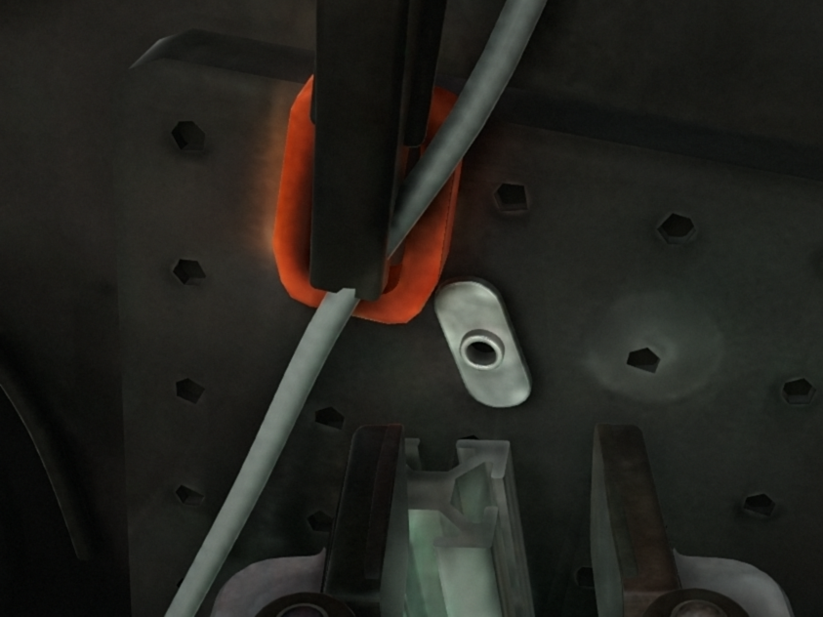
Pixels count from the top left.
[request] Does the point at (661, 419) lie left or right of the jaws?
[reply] Going by the photo, right.
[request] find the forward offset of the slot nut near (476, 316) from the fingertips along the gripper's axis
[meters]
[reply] 0.028 m in the pointing direction.
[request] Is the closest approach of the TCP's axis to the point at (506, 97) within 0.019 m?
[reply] nope
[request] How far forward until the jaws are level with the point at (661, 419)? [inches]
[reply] 1.2 in along the approach axis.
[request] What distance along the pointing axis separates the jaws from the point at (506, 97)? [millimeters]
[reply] It's 35 mm.
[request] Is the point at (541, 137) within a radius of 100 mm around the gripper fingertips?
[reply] yep
